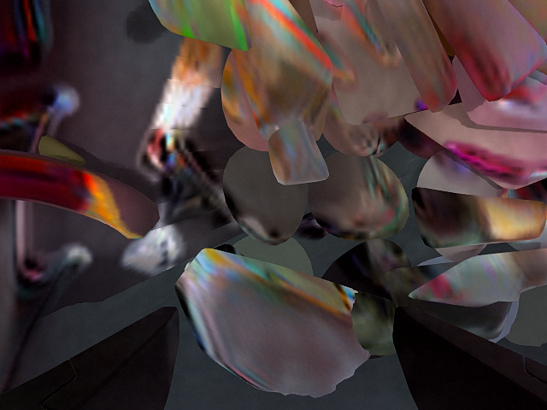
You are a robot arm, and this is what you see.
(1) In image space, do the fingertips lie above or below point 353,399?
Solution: In the frame, the fingertips are above point 353,399.
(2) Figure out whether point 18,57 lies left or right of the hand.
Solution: Left!
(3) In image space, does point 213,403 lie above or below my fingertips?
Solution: Point 213,403 appears below the fingertips in the camera image.
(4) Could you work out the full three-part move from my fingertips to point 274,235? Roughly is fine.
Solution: Point 274,235 is 0 centimeters left, 2 centimeters up and 1 centimeter forward.
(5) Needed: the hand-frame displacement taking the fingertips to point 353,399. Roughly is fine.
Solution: Move the gripper 2 centimeters right, 3 centimeters down and 1 centimeter forward.
